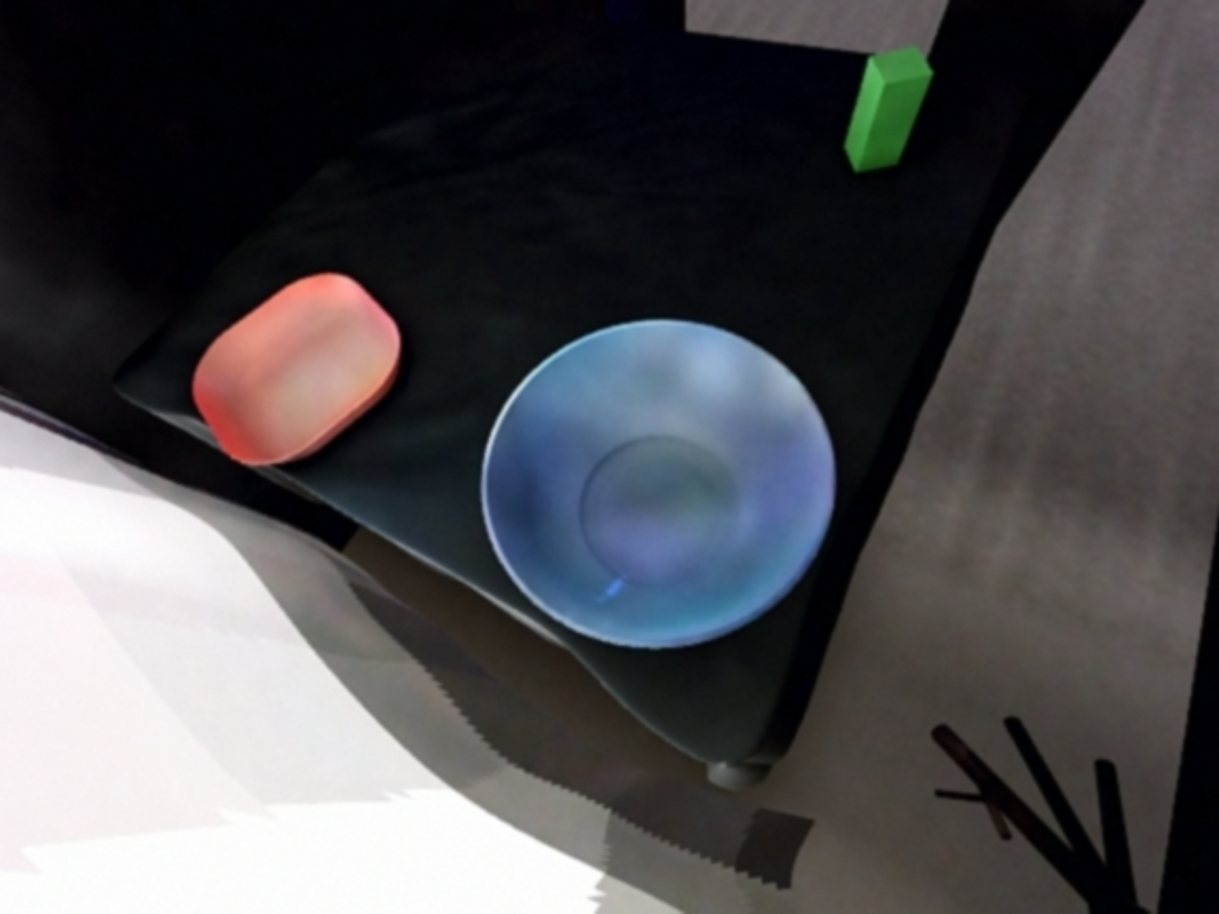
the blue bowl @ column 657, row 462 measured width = 15 cm
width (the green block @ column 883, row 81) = 4 cm
